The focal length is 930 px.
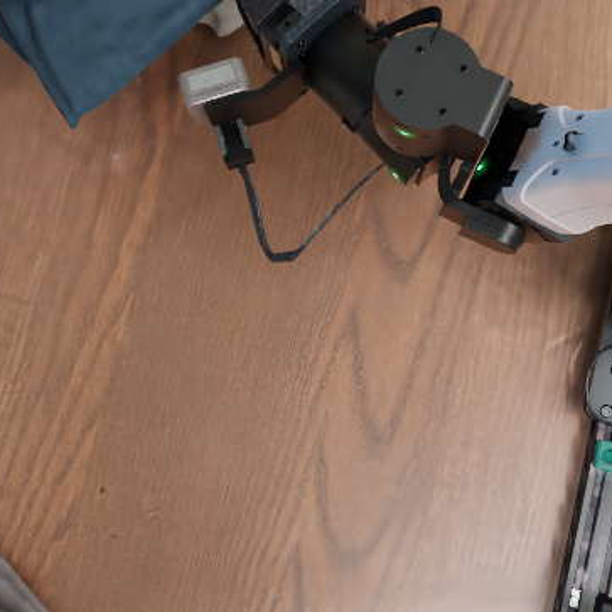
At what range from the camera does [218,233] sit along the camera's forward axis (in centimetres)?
78.2

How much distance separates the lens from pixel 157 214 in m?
0.79

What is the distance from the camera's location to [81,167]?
0.79m

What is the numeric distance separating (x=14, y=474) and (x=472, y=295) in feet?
1.33

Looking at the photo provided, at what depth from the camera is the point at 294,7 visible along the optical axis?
54.6cm

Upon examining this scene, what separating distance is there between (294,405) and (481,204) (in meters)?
0.28

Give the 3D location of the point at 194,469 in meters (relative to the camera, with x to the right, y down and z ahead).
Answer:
(-0.091, 0.133, 0.764)

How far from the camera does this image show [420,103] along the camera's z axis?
1.603 feet

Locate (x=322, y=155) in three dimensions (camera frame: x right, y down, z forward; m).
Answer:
(0.014, -0.128, 0.785)

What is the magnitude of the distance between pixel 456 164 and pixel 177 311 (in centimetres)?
26.5

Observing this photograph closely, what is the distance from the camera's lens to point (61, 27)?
23.20 inches

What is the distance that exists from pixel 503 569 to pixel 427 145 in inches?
15.24

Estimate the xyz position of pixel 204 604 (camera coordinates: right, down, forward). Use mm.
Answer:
(-81, 239, 753)

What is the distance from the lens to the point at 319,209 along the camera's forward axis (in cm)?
78.1

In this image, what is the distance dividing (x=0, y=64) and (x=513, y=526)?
1.918 feet

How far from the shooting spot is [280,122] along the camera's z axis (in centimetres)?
78.9

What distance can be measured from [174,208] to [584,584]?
0.45 m

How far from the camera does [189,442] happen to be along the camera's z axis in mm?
766
